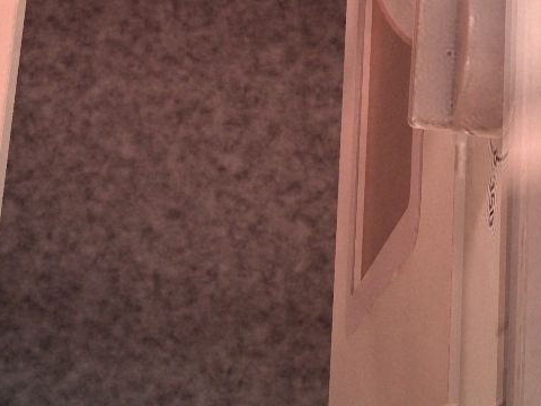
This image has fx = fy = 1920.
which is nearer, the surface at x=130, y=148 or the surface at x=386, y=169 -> The surface at x=386, y=169 sits closer.
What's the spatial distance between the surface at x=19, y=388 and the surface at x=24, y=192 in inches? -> Roughly 4 inches in a straight line.
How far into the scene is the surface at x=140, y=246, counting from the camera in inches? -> Close to 41 inches.
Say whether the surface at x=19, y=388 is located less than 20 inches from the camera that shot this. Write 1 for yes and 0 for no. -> 0
